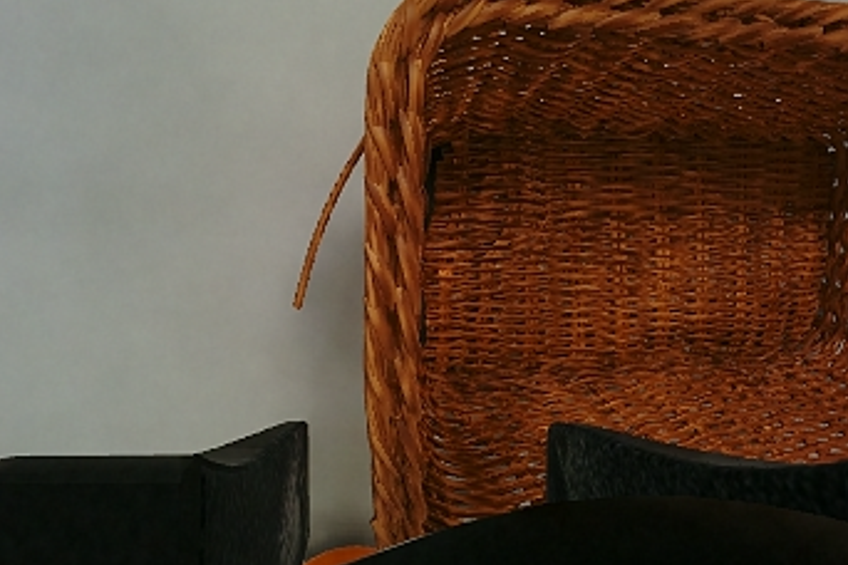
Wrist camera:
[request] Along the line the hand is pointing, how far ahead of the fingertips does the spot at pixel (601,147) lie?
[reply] 11.7 centimetres
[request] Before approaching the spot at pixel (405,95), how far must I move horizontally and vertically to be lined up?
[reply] 0.3 centimetres to the left, then 8.7 centimetres up
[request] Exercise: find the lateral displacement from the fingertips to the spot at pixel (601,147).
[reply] 9.6 centimetres to the right
